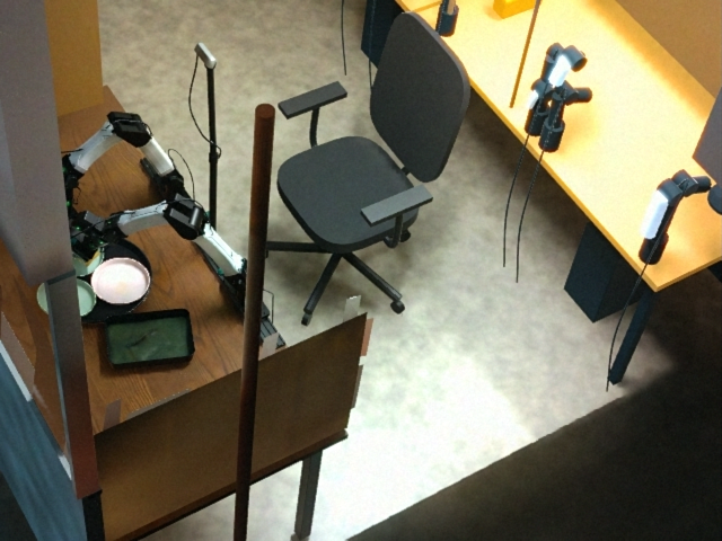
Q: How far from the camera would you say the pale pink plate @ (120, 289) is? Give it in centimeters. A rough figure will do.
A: approximately 444 centimetres
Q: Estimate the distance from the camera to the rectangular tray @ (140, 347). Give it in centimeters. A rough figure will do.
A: approximately 431 centimetres
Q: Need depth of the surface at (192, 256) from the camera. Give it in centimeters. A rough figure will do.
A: approximately 456 centimetres
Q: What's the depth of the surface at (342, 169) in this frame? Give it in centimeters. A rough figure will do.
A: approximately 522 centimetres
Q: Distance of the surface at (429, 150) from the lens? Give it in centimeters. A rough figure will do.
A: approximately 498 centimetres
